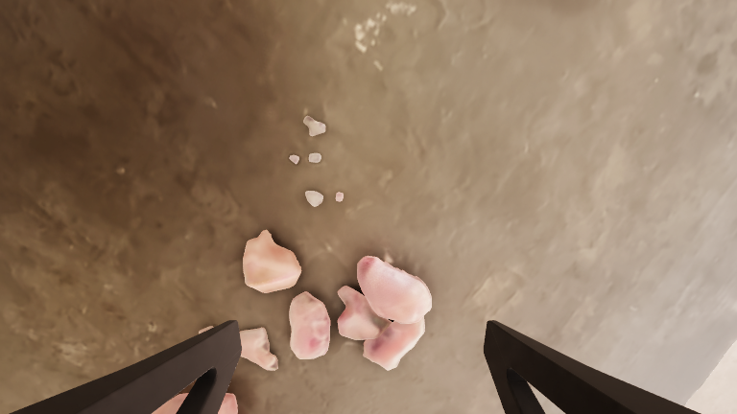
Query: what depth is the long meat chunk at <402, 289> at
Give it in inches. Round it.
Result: 7 inches
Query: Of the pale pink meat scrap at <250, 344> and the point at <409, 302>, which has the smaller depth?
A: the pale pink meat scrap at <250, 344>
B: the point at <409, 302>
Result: B
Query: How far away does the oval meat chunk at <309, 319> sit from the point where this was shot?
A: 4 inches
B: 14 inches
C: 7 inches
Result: C
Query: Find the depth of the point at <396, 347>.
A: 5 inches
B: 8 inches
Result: B
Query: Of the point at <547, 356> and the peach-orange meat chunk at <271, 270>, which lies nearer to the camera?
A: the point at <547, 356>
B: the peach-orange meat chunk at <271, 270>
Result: A
